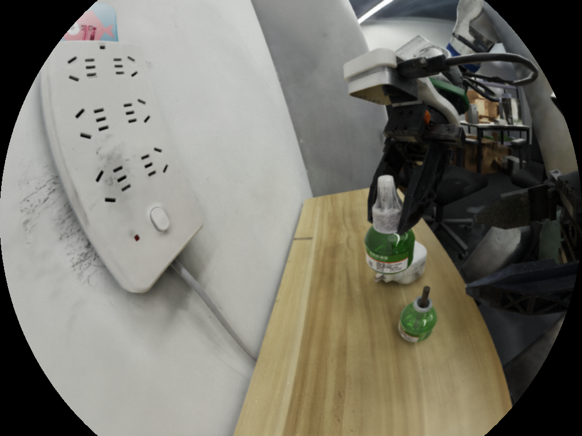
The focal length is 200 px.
How much deeper does the power strip cord at (x=179, y=266) sit in the image than the white power strip at (x=102, y=99) (cm)? Answer: Looks like 6.9 centimetres.
What distance separates the green liquid bottle at (x=397, y=254) from the camera (cm)? Answer: The camera is 13.7 centimetres from the green liquid bottle at (x=397, y=254).
Given point (x=130, y=363) and point (x=200, y=158), return the one closer to the camera. Answer: Closer: point (x=130, y=363)
How far away does point (x=365, y=290) sit from the point where this was shot (cm)? Answer: Roughly 26.7 centimetres.
distance from camera to point (x=156, y=168) (cm)? Answer: It's roughly 11.7 centimetres from the lens.
Report the depth value at point (x=285, y=121). In cm, please. Answer: I'd say 62.9 centimetres.
How far does the white power strip at (x=102, y=99) sit from the power strip cord at (x=179, y=266) (cm)? Answer: My estimate is 13.3 centimetres.
How far does the camera sit from point (x=419, y=369) (cm)? Answer: Its depth is about 13.8 centimetres.
